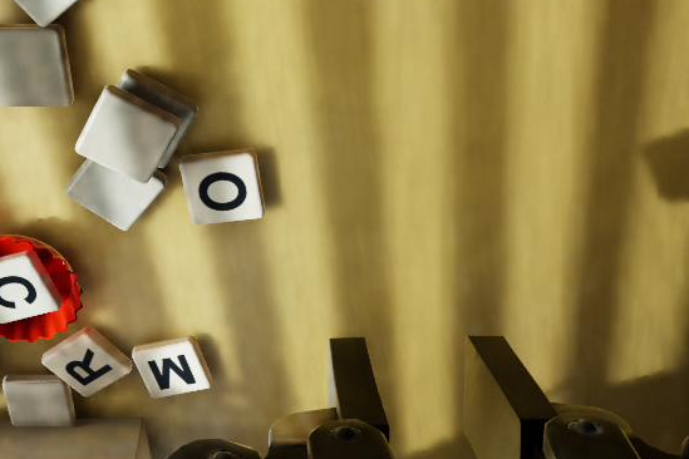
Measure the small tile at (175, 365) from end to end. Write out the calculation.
True span ≈ 1.9 cm
Edge pixels: (140, 373), (204, 360)
Span in the image = √((204 - 140)² + (373 - 360)²) = 65 px
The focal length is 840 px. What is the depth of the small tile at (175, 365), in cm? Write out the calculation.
Depth = focal length · true span / span in the image = 840 · 1.9 / 65 = 24.6 cm
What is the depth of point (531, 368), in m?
0.25
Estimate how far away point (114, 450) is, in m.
0.25
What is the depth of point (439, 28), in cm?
18.7
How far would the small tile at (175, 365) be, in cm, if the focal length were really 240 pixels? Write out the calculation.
Depth = focal length · true span / span in the image = 240 · 1.9 / 65 = 7.0 cm
